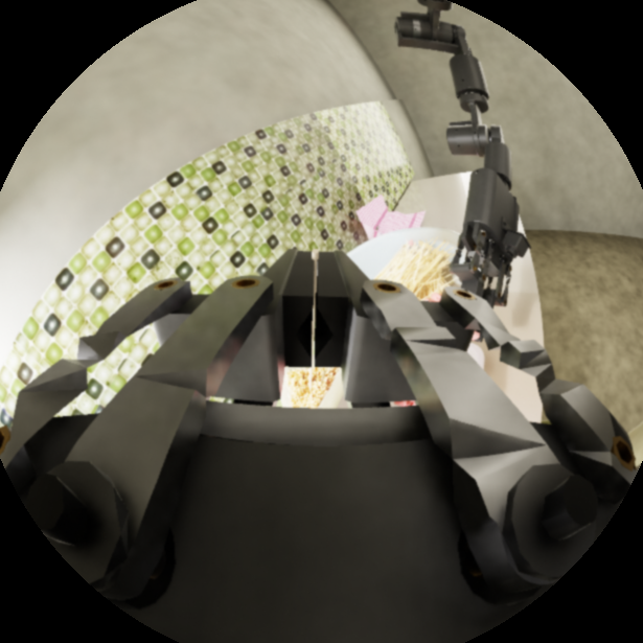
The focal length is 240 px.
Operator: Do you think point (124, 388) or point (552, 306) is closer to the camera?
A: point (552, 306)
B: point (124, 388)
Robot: B
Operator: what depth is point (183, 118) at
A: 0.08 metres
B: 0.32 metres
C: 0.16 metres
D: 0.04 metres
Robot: B
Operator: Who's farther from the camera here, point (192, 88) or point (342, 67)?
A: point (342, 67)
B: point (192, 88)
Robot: A
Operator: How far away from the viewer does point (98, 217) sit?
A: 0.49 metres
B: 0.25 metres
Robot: B
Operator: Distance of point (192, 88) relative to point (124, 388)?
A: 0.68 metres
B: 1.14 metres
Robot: A
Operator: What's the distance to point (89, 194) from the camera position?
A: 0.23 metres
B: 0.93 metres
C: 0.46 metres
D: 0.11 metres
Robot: A
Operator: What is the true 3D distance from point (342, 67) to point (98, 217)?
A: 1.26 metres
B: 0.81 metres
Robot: A
